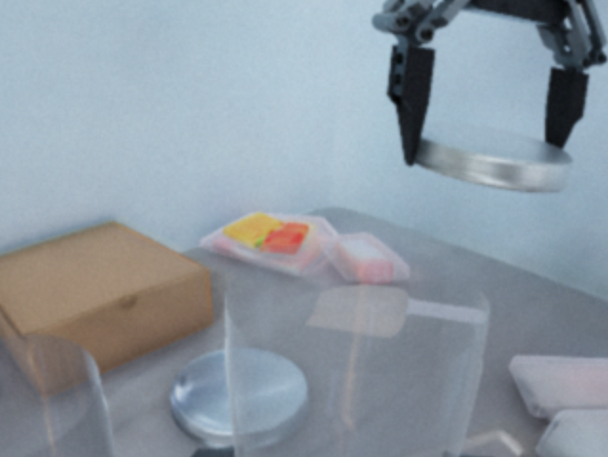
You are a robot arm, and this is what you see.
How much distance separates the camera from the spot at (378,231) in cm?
approx. 65.5 centimetres
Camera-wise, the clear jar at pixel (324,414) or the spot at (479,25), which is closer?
the clear jar at pixel (324,414)
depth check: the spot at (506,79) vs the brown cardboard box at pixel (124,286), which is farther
the spot at (506,79)
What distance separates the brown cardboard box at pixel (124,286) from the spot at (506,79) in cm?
approx. 44.8 centimetres
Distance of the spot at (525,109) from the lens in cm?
approx. 53.4 centimetres
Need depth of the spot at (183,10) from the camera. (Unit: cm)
approx. 50.3 centimetres
